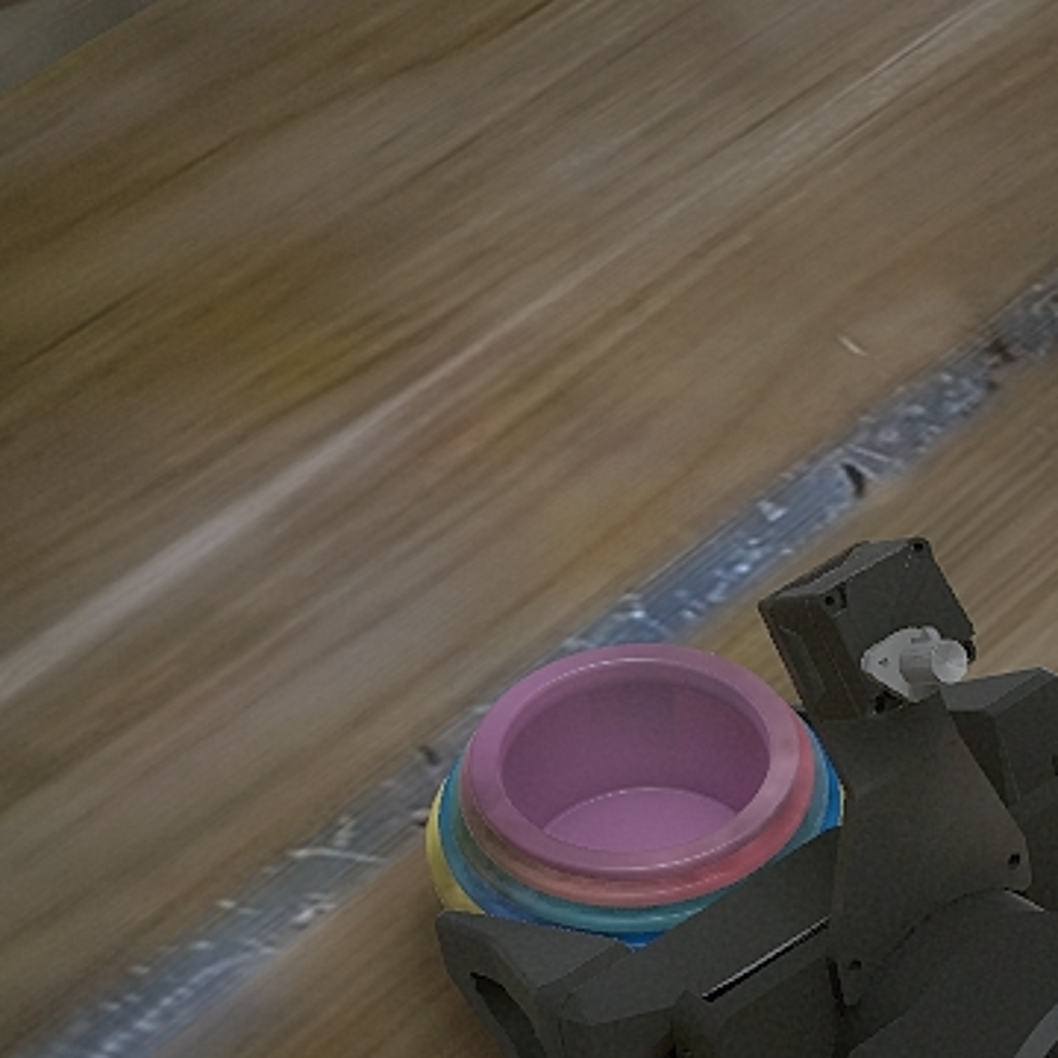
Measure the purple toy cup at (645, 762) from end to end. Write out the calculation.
True size: about 6.5 cm
Opposite edges: (468, 762), (798, 762)
Apparent size = 798 - 468 = 330 px
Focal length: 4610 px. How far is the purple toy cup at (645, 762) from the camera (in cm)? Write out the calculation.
Depth = focal length * true size / apparent size = 4610 * 6.5 / 330 = 90.8 cm
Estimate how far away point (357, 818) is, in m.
0.993
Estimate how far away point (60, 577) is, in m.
1.054
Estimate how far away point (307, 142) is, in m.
1.180
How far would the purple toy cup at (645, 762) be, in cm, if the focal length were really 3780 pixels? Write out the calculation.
Depth = focal length * true size / apparent size = 3780 * 6.5 / 330 = 74.5 cm
